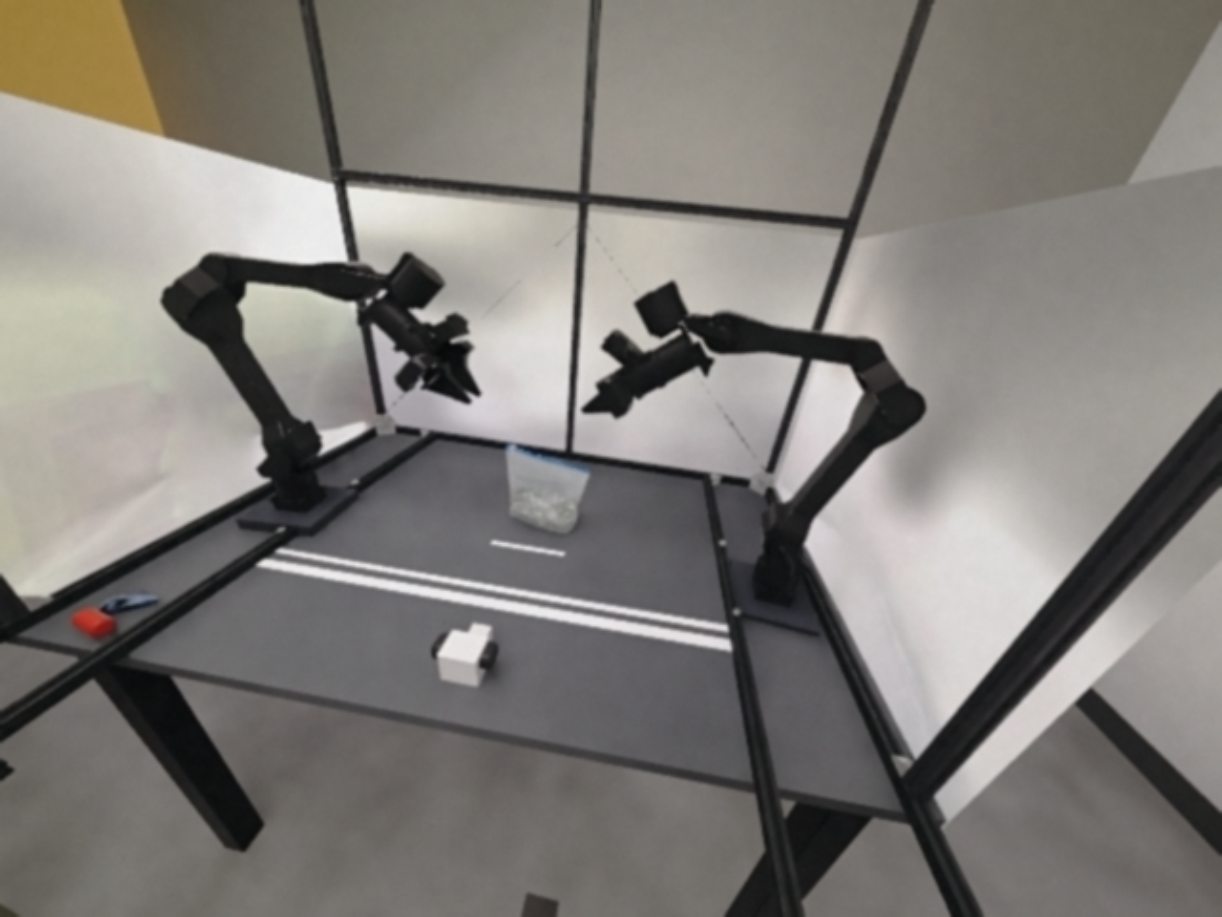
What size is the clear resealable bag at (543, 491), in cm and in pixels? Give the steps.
Actual size ≈ 15.9 cm
Edge pixels: (510, 481), (578, 502)
Size in pixels = sqrt((578 - 510)^2 + (502 - 481)^2) = 71 px
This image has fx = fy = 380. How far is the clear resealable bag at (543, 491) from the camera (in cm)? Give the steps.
Depth = focal length * actual size / size in pixels = 380 * 15.9 / 71 = 85.1 cm
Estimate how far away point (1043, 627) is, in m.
0.321
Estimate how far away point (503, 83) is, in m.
1.623
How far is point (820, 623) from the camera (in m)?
0.663
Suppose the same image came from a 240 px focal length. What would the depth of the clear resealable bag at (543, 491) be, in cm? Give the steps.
Depth = focal length * actual size / size in pixels = 240 * 15.9 / 71 = 53.7 cm
